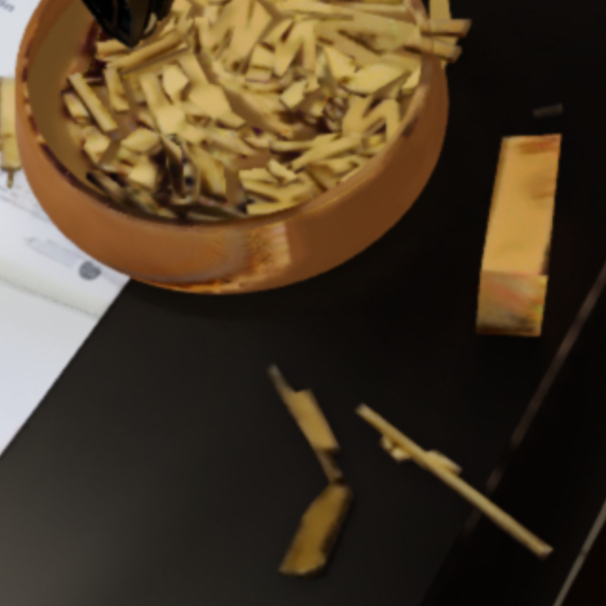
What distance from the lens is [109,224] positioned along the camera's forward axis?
662 mm

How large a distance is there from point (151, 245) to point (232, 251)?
0.093 ft

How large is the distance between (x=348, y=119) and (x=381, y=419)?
116mm

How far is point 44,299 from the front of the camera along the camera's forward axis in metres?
0.69

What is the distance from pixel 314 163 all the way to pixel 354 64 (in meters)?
0.04

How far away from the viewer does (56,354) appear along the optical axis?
68.0 centimetres

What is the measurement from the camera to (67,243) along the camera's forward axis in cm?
70.5

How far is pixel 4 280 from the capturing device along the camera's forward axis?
69.8 cm

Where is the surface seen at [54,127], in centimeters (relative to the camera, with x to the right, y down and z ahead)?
(-9.2, -6.5, 69.9)

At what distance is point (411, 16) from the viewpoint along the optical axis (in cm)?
72.0

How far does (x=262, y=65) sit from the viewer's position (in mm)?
708

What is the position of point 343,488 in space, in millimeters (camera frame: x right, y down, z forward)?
(14, 63, 643)

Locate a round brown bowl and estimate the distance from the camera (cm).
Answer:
[306,226], 65.5 cm

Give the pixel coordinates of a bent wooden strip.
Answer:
[318, 517]

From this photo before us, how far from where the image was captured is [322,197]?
652mm
